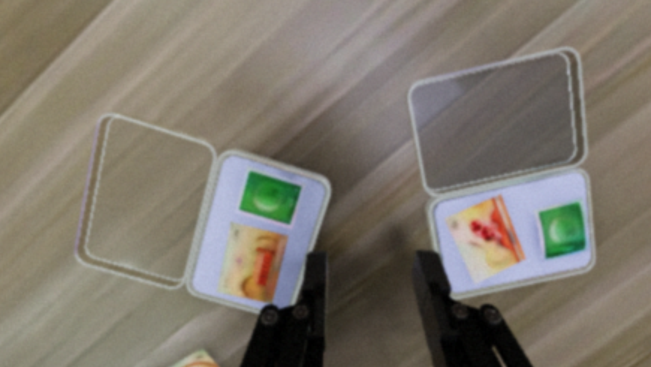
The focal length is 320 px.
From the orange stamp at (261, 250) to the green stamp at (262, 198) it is 2.8 centimetres.
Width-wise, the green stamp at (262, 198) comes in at 3.0 centimetres.
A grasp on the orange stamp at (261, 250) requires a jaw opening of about 2.9 centimetres.
